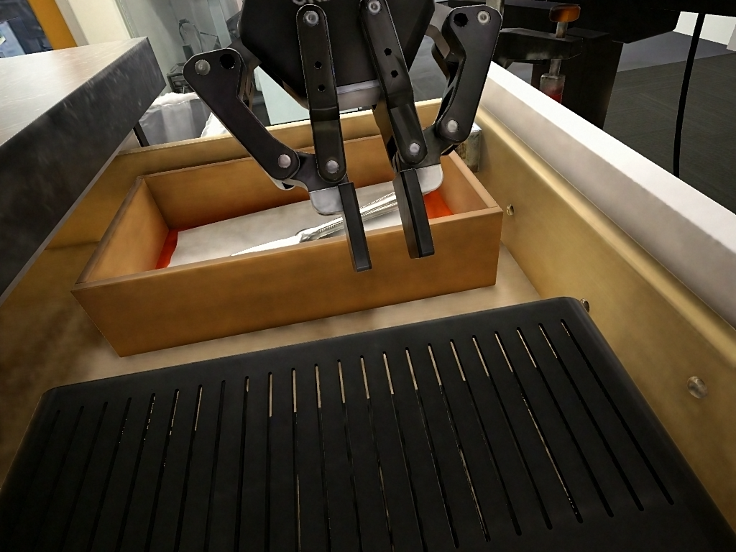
**What is the depth separation between point [614, 392] and point [574, 300], the farther of the two? In cm, please. No need to be exact.**
Approximately 4 cm.

**Along the viewing direction, how far away is point [487, 20]? In cm, please. No need to be exact.**
18 cm from the camera.

**From this vantage point, how far off is point [578, 181]? In cm, please. No need to be exact.**
Roughly 24 cm from the viewpoint.

**Find the distance between point [46, 423] and the camera. In cm, please. No need to be exact.**
That's 18 cm.

**For point [565, 156] and point [18, 503], how much farther from the camera is the first? In cm, please. No need to be exact.**
by 9 cm

**Report the point-to-point distance between point [46, 423] and point [574, 300]. In cm, please. No need to be exact.**
They're about 24 cm apart.

